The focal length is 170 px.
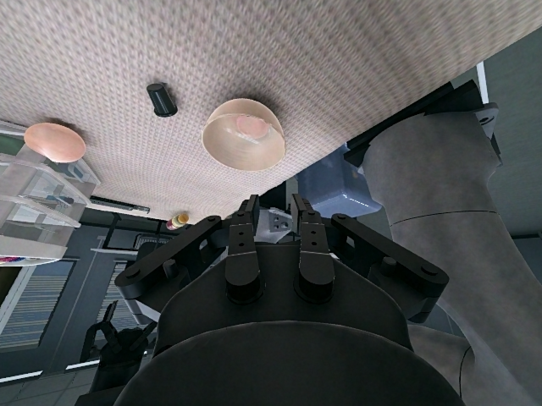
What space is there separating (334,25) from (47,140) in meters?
0.416

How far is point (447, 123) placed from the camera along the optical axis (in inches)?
8.64

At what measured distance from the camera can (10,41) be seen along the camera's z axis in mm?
176

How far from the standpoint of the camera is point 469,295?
0.538 ft

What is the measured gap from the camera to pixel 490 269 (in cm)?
16.4

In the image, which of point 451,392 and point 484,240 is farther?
point 484,240

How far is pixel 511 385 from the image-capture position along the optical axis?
5.23 inches

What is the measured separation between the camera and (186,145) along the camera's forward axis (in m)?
0.319

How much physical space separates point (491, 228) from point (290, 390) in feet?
0.929

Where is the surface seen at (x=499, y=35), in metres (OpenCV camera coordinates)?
(0.218, -0.160, 0.158)

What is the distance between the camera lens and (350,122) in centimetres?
25.6

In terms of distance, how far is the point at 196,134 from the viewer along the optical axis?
29.0 centimetres

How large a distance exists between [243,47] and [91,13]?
0.139 m

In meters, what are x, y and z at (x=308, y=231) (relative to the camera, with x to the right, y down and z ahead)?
(0.019, 0.015, 0.085)

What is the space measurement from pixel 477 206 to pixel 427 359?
185 mm

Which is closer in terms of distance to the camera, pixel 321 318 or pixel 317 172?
pixel 321 318

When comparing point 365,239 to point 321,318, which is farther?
point 365,239

